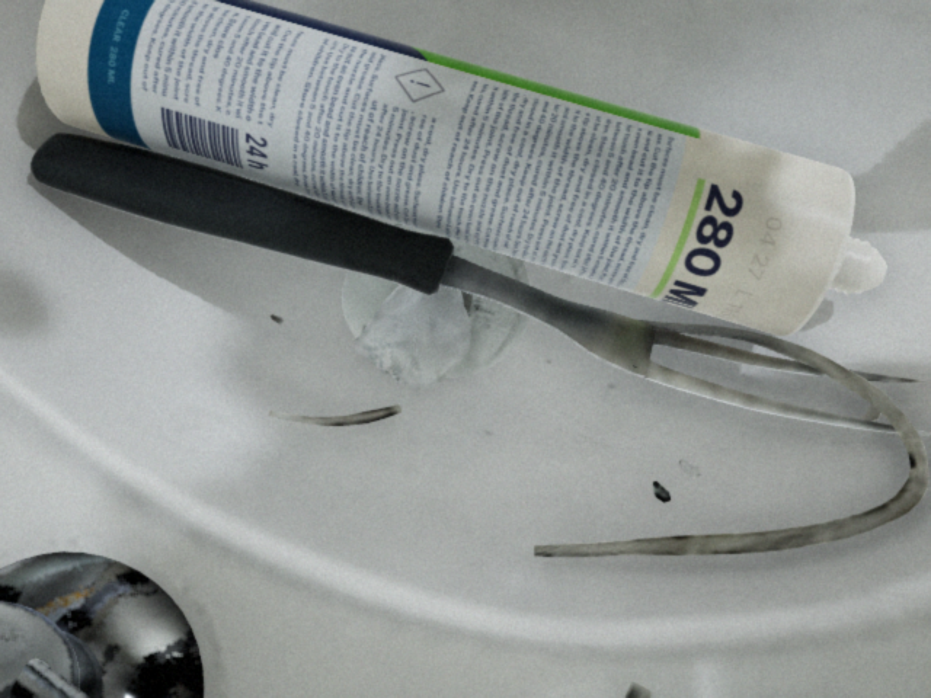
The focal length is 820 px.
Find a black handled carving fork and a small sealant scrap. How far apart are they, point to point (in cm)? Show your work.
Black handled carving fork: at (121, 188), depth ≈ 22.6 cm
Small sealant scrap: at (380, 413), depth ≈ 24.5 cm
Gap in the image plane ≈ 9.4 cm
Depth gap = 24.5 − 22.6 = 1.9 cm
Total distance = √(gap in the image plane² + depth gap²) = √(9.4² + 1.9²) = 9.6 cm
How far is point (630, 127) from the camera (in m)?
0.212
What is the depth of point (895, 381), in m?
0.218
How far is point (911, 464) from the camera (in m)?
0.196
